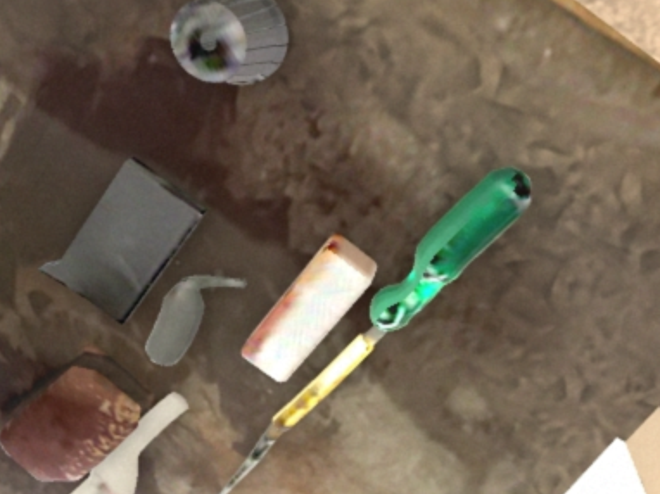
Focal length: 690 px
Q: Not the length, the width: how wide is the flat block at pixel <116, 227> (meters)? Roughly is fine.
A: About 0.05 meters
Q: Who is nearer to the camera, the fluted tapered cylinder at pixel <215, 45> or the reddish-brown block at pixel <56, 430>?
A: The fluted tapered cylinder
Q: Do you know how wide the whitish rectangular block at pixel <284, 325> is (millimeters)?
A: About 34 millimeters
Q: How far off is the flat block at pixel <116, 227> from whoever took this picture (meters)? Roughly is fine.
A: About 0.41 meters
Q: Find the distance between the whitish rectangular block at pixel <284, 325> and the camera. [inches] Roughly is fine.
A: About 16 inches
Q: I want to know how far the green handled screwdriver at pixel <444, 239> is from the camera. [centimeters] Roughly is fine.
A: About 37 centimeters
